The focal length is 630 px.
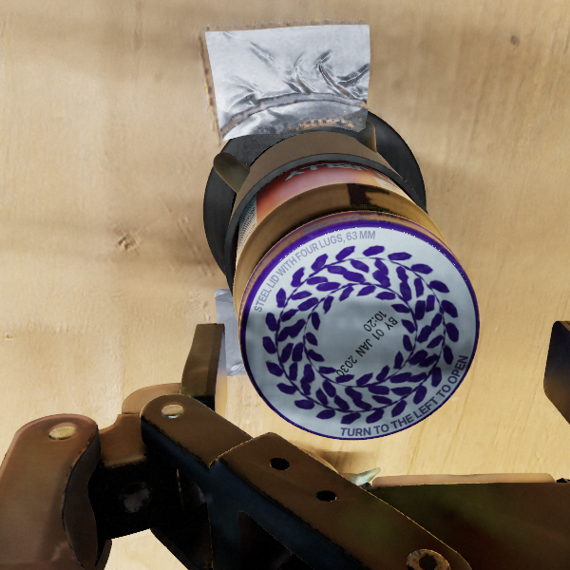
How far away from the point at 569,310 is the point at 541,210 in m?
0.06

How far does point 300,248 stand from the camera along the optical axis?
0.524 feet

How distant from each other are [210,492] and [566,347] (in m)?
0.10

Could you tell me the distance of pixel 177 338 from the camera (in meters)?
0.32

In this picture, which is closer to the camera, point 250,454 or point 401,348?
point 250,454

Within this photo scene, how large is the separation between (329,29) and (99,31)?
0.320 ft

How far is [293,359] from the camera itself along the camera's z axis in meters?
0.17

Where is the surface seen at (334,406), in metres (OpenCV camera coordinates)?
(0.014, 0.034, 0.177)

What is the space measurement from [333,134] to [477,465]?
0.21 metres

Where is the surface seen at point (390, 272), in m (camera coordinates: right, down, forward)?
(0.028, -0.003, 0.164)

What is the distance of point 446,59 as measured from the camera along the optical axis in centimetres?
27.5

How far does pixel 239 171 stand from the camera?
268 mm

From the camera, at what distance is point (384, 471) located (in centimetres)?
35.1

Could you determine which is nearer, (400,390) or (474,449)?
(400,390)

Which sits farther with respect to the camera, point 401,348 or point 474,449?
point 474,449

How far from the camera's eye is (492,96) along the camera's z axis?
0.28 meters

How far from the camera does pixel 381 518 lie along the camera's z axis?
3.29 inches
